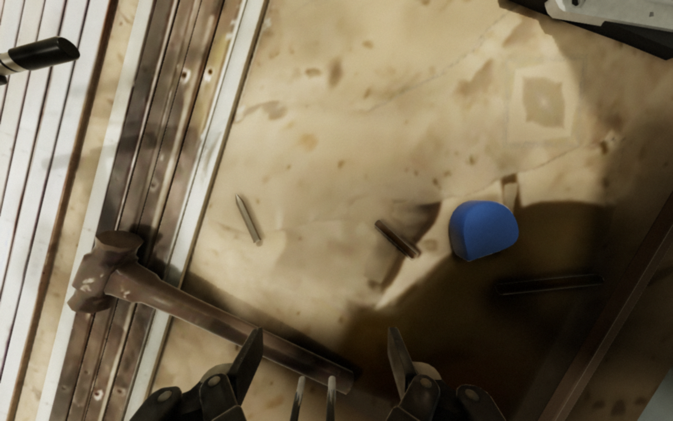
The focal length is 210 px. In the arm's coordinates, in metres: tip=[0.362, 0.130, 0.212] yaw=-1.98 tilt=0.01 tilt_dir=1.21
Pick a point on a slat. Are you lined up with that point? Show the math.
Slat: at (38, 97)
Going straight down, the gripper lands at: (331, 269)
Error right in the picture ~ -0.345 m
Error up in the picture ~ 0.209 m
Picture right, in the arm's axes = (cos(yaw), sin(yaw)) = (cos(-1.98), sin(-1.98)) = (-0.398, -0.917)
Picture up, in the arm's axes = (-sin(yaw), cos(yaw)) = (0.917, -0.398)
Move = error right * picture right + error up * picture up = -0.345 * (-0.398, -0.917) + 0.209 * (0.917, -0.398) = (0.329, 0.233) m
Goal = tip + move = (0.362, 0.130) + (0.329, 0.233) = (0.691, 0.363) m
Length of the move = sqrt(0.329**2 + 0.233**2) = 0.403 m
Lined up (within 0.02 m)? 0.403 >= 0.02, so no
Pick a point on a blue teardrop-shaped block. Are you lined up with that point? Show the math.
Blue teardrop-shaped block: at (480, 236)
Going straight down, the gripper lands at: (331, 269)
Error right in the picture ~ 0.162 m
Error up in the picture ~ 0.053 m
Picture right, in the arm's axes = (cos(yaw), sin(yaw)) = (cos(-1.98), sin(-1.98)) = (-0.398, -0.917)
Picture up, in the arm's axes = (-sin(yaw), cos(yaw)) = (0.917, -0.398)
Move = error right * picture right + error up * picture up = 0.162 * (-0.398, -0.917) + 0.053 * (0.917, -0.398) = (-0.016, -0.170) m
Goal = tip + move = (0.362, 0.130) + (-0.016, -0.170) = (0.346, -0.040) m
Length of the move = sqrt((-0.016)**2 + (-0.170)**2) = 0.171 m
Lined up (within 0.02 m)? 0.171 >= 0.02, so no
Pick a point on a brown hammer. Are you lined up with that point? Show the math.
Brown hammer: at (121, 271)
Going straight down, the gripper lands at: (331, 269)
Error right in the picture ~ -0.233 m
Error up in the picture ~ 0.011 m
Picture right, in the arm's axes = (cos(yaw), sin(yaw)) = (cos(-1.98), sin(-1.98)) = (-0.398, -0.917)
Picture up, in the arm's axes = (-sin(yaw), cos(yaw)) = (0.917, -0.398)
Move = error right * picture right + error up * picture up = -0.233 * (-0.398, -0.917) + 0.011 * (0.917, -0.398) = (0.103, 0.209) m
Goal = tip + move = (0.362, 0.130) + (0.103, 0.209) = (0.465, 0.339) m
Length of the move = sqrt(0.103**2 + 0.209**2) = 0.233 m
Lined up (within 0.02 m)? 0.233 >= 0.02, so no
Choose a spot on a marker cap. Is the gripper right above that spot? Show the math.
Marker cap: at (64, 51)
Going straight down, the gripper lands at: (331, 269)
Error right in the picture ~ -0.204 m
Error up in the picture ~ 0.208 m
Picture right, in the arm's axes = (cos(yaw), sin(yaw)) = (cos(-1.98), sin(-1.98)) = (-0.398, -0.917)
Picture up, in the arm's axes = (-sin(yaw), cos(yaw)) = (0.917, -0.398)
Move = error right * picture right + error up * picture up = -0.204 * (-0.398, -0.917) + 0.208 * (0.917, -0.398) = (0.272, 0.104) m
Goal = tip + move = (0.362, 0.130) + (0.272, 0.104) = (0.634, 0.234) m
Length of the move = sqrt(0.272**2 + 0.104**2) = 0.291 m
Lined up (within 0.02 m)? 0.291 >= 0.02, so no
